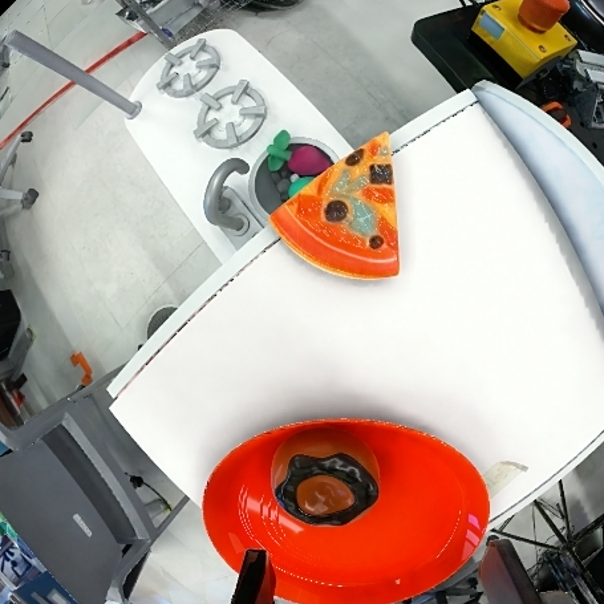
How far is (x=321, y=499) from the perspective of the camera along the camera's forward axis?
0.147 m

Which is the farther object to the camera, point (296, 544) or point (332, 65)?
point (332, 65)

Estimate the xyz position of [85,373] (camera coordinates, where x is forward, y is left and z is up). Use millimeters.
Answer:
(1167, 966, -289)

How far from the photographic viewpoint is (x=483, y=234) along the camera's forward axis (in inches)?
5.58

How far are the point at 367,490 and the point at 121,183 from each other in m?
1.277

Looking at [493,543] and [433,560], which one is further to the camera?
[433,560]

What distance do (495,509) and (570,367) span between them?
0.113 metres

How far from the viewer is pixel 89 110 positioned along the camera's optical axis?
3.352 ft

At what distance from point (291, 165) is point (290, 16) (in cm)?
91.6

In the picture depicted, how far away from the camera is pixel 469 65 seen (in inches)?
8.59

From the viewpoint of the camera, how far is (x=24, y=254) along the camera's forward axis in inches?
45.47

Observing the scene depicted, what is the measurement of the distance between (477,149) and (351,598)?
0.319m

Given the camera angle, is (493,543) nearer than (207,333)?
Yes

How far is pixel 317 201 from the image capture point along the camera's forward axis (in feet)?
0.442

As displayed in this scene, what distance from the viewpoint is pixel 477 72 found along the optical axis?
21.8 cm

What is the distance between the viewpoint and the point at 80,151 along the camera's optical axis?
1048mm

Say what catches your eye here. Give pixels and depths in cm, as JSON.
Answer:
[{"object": "toy pizza slice", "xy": [348, 193], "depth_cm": 13.3}, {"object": "toy sink basin", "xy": [266, 201], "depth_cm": 55.4}, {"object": "emergency stop button", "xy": [515, 31], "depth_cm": 15.8}, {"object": "purple toy vegetable", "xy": [309, 159], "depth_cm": 49.6}, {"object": "donut", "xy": [340, 482], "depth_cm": 14.0}]

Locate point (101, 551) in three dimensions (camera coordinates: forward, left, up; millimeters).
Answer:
(514, 534, -595)
